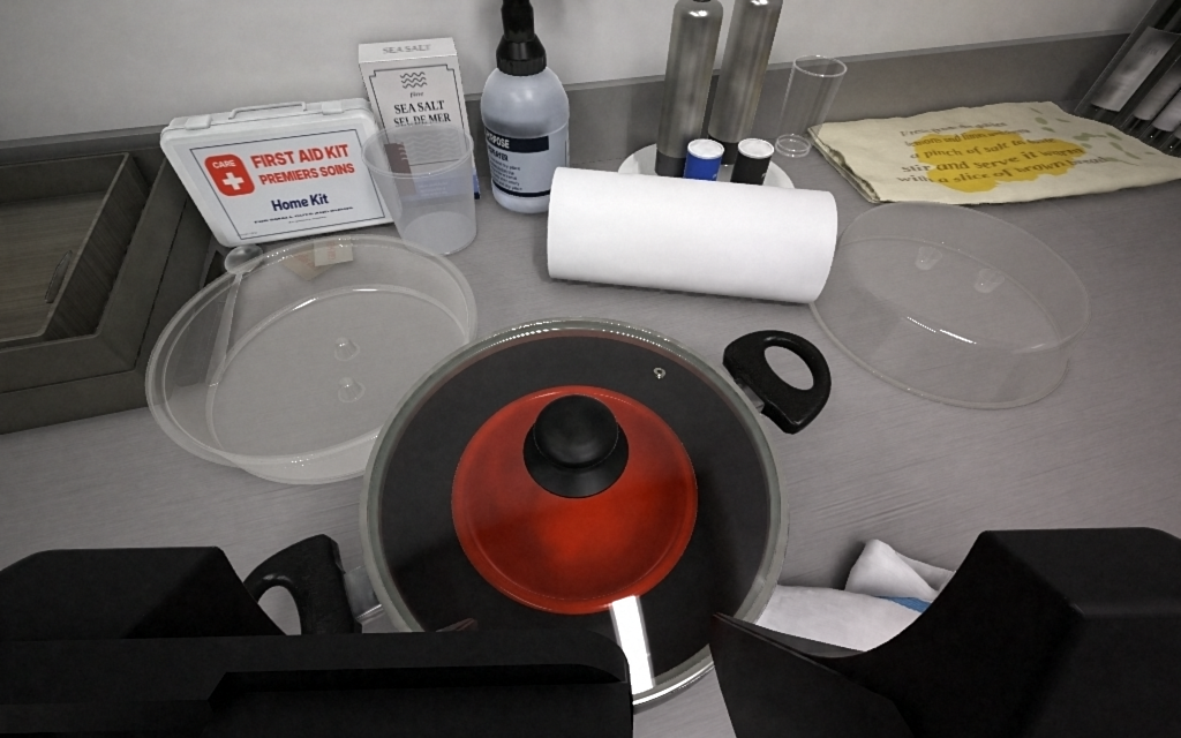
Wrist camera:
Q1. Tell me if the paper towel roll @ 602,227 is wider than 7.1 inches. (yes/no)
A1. no

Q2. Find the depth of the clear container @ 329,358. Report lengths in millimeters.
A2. 487

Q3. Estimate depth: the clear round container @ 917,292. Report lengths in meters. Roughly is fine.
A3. 0.47

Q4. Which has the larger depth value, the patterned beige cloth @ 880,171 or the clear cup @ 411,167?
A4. patterned beige cloth

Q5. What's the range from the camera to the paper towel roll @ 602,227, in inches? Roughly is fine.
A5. 20

